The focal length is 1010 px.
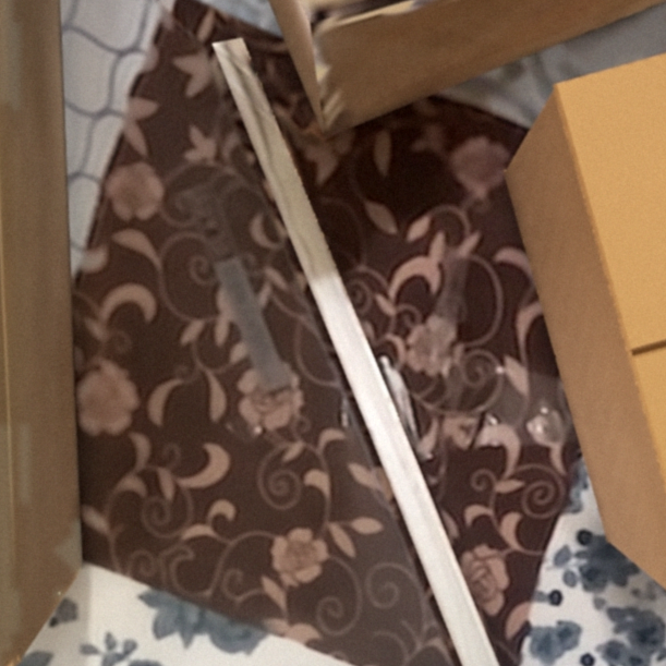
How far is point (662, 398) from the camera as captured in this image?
268 millimetres

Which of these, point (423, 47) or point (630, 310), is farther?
point (423, 47)

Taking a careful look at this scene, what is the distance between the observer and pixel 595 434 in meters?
0.353

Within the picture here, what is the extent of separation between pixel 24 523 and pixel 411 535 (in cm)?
16.3

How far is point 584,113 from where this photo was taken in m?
0.271

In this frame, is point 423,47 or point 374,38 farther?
point 423,47

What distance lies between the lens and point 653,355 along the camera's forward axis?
26.8cm

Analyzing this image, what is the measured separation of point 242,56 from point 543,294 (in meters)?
0.151

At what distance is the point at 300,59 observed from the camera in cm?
36.6

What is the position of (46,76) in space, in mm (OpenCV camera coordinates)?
(-101, -90, 362)

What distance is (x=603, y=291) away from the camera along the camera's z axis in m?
0.280

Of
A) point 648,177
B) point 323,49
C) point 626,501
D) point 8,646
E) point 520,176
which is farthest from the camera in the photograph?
point 520,176

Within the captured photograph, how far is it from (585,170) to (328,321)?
149 millimetres

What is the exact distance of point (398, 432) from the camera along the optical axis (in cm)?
39.3

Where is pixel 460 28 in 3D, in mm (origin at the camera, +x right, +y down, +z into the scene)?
(42, -100, 330)

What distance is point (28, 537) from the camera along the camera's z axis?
28.5 centimetres

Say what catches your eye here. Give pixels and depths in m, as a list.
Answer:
- long white ruler [412, 492]: 0.392 m

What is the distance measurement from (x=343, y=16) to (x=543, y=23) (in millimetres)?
100
